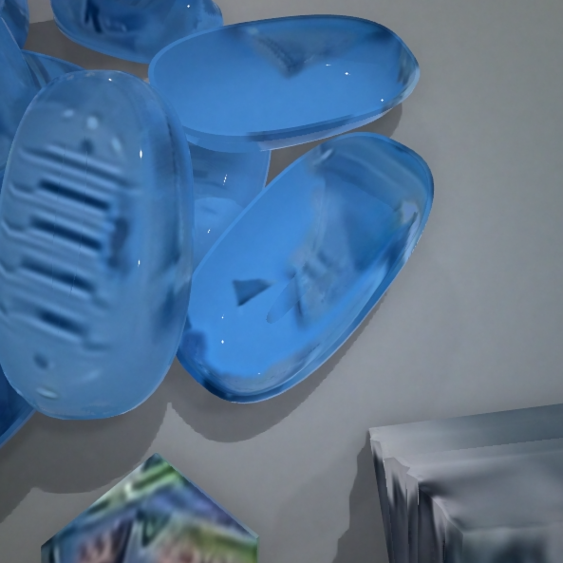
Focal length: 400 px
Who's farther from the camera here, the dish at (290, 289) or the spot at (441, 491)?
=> Looks like the dish at (290, 289).
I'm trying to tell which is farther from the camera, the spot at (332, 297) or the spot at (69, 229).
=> Probably the spot at (332, 297).
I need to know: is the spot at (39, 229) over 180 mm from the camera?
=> No.
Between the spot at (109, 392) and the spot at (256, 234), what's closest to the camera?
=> I'd say the spot at (109, 392).
